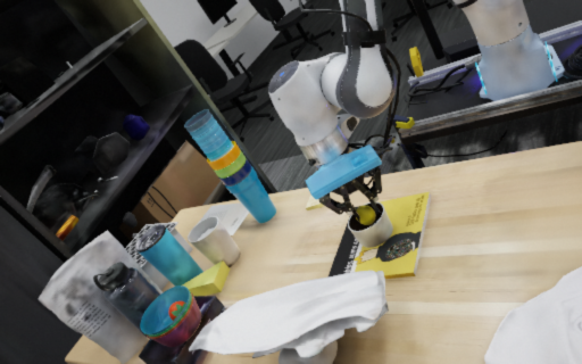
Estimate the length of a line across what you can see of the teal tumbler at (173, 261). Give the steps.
Actual span ≈ 16.7 cm
Opposite edges: (145, 233), (191, 279)
Span in the image = √((191 − 145)² + (279 − 233)²) = 65 px
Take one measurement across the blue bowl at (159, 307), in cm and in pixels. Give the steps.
Actual span ≈ 12.5 cm
Opposite edges: (143, 332), (187, 288)
Span in the image = √((187 − 143)² + (332 − 288)²) = 62 px
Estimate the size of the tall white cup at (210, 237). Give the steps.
Actual span ≈ 14.2 cm
Opposite edges: (197, 224), (236, 262)
Span in the image = √((236 − 197)² + (262 − 224)²) = 54 px
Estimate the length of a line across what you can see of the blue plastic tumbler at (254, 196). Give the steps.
Actual span ≈ 7.0 cm
Opposite edges: (243, 205), (265, 190)
Span in the image = √((265 − 243)² + (205 − 190)²) = 27 px
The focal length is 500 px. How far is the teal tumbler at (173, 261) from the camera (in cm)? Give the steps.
Distance from the camera = focal length × actual span / span in the image = 500 × 16.7 / 65 = 128.5 cm
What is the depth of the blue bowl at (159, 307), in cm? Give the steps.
Distance from the camera = focal length × actual span / span in the image = 500 × 12.5 / 62 = 100.8 cm
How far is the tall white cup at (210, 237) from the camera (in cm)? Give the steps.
Distance from the camera = focal length × actual span / span in the image = 500 × 14.2 / 54 = 131.5 cm
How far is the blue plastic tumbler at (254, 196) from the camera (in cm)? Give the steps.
Distance from the camera = focal length × actual span / span in the image = 500 × 7.0 / 27 = 129.6 cm
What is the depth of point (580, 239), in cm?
80.1
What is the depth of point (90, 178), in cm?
216.8
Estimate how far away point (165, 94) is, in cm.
238.1
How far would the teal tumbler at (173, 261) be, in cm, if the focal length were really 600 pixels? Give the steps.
Distance from the camera = focal length × actual span / span in the image = 600 × 16.7 / 65 = 154.2 cm
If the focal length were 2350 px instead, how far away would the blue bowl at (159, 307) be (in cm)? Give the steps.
Distance from the camera = focal length × actual span / span in the image = 2350 × 12.5 / 62 = 473.8 cm
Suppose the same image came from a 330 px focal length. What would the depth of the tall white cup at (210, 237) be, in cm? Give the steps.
Distance from the camera = focal length × actual span / span in the image = 330 × 14.2 / 54 = 86.8 cm
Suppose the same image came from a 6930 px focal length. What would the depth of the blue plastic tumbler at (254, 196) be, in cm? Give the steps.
Distance from the camera = focal length × actual span / span in the image = 6930 × 7.0 / 27 = 1796.7 cm
